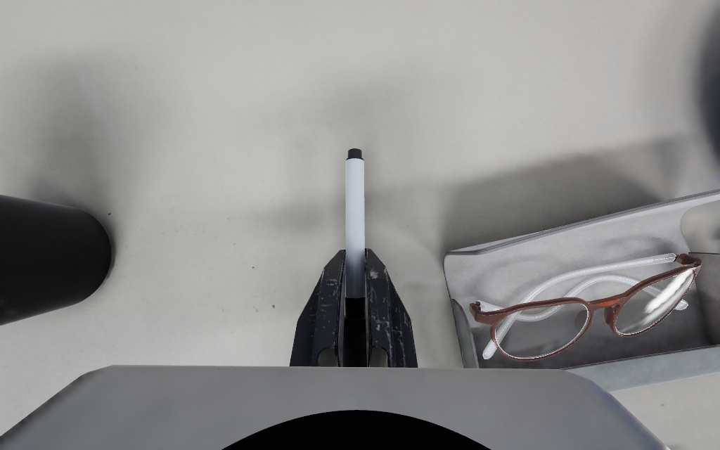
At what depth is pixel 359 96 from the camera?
0.548 feet

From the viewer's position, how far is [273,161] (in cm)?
16.4

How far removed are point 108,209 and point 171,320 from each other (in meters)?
0.081

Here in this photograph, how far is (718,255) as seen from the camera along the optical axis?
0.145m

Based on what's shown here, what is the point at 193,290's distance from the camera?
0.522ft

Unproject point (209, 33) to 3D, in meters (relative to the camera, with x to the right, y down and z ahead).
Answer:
(-0.099, -0.127, 0.169)

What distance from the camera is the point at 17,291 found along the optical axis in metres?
0.114

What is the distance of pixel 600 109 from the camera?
0.167 metres

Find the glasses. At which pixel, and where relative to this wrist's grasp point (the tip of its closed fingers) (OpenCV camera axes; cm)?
(652, 297), offset (15.9, 2.5, 0.8)

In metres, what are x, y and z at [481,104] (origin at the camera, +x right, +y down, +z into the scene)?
(0.079, -0.079, 0.167)

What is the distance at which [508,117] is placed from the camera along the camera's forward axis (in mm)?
167

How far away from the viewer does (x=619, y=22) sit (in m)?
0.171

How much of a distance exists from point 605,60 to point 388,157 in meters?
0.158

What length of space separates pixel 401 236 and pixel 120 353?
0.612ft

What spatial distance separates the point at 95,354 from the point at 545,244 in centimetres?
28.4

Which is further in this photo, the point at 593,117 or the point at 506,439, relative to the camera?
the point at 593,117

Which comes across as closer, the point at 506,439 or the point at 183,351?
the point at 506,439
